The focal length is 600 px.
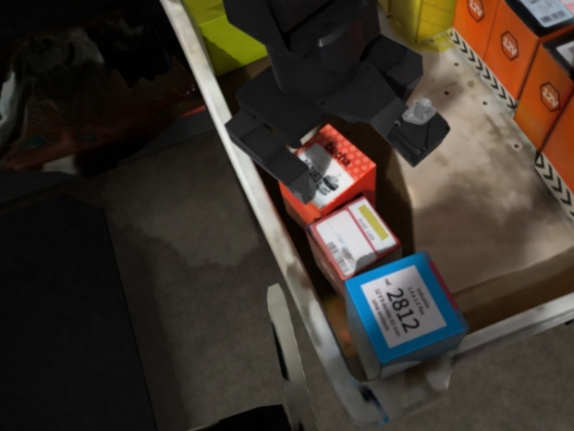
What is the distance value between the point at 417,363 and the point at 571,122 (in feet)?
0.779

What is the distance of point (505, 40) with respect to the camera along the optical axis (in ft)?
1.830

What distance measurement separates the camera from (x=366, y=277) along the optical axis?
0.415 meters

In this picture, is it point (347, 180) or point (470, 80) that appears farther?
point (470, 80)

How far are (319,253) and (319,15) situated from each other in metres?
0.204

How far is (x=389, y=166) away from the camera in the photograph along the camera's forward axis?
598mm

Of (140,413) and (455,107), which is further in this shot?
(140,413)

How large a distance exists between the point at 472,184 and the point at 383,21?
22.7cm

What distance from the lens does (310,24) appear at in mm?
353

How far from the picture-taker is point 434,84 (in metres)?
0.633

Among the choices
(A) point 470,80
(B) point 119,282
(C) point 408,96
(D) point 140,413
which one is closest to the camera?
(C) point 408,96

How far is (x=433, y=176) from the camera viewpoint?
586mm

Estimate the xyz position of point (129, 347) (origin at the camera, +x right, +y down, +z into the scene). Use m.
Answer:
(-0.236, 0.198, 0.925)

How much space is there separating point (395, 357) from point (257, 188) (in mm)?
195

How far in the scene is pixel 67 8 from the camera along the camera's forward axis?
1268 millimetres

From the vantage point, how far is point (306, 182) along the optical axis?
421 mm

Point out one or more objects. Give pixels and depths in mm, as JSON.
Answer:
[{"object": "blue box", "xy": [382, 306], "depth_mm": 402}]

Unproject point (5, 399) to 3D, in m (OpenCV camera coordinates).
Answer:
(-0.414, 0.269, 0.913)
